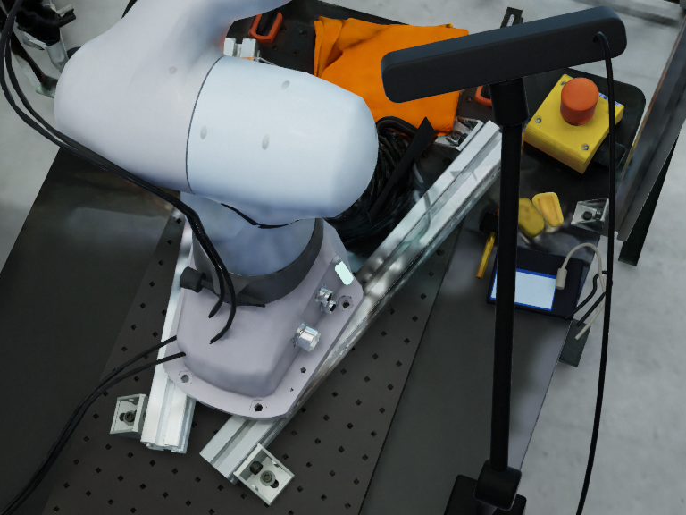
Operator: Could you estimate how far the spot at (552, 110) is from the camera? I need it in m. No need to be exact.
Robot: 1.3
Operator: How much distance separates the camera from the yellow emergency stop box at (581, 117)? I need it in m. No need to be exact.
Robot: 1.3
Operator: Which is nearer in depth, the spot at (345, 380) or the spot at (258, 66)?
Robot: spot at (258, 66)
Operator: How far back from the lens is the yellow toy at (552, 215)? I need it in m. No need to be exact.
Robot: 1.3
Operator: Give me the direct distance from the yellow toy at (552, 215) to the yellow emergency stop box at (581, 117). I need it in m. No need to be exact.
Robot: 0.1
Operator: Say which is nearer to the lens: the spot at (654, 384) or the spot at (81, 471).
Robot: spot at (81, 471)
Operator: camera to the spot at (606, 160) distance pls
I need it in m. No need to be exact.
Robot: 1.3
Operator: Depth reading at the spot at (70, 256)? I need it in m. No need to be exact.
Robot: 1.4
